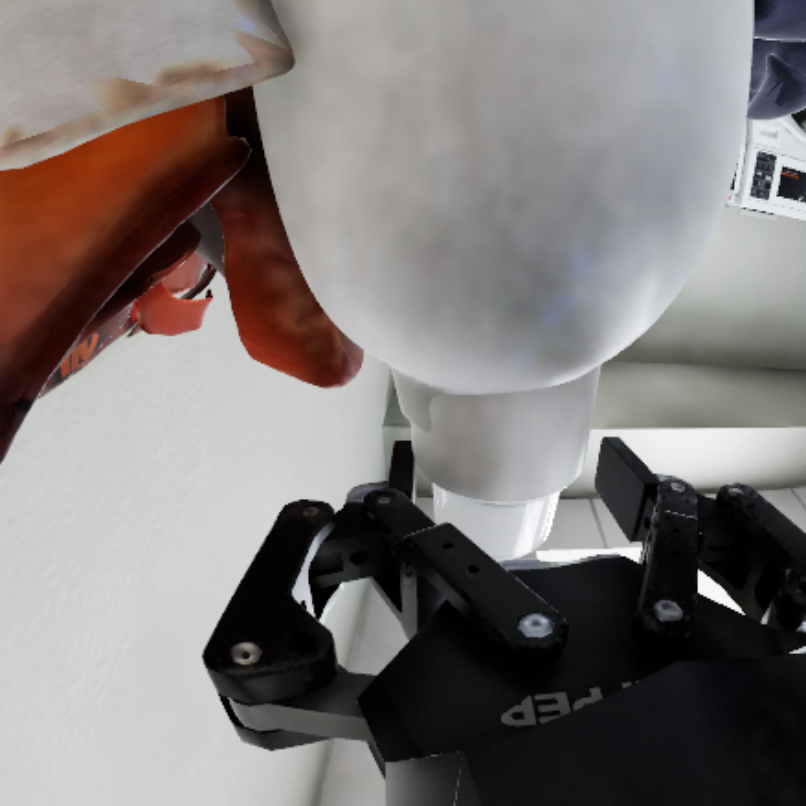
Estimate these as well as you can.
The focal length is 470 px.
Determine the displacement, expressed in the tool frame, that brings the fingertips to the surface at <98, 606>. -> The TCP reaches the surface at <98, 606> after a tool-frame translation of 344 millimetres left, 239 millimetres down and 112 millimetres forward.
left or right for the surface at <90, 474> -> To center on the surface at <90, 474>, the arm must translate left.
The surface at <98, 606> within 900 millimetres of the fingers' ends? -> yep
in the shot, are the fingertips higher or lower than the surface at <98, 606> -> The fingertips are higher in the shot.
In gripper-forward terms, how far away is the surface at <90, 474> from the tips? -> Only counting the approach direction, the surface at <90, 474> is forward of the fingertip plane by 167 millimetres.
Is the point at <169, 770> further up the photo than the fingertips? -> Nope.
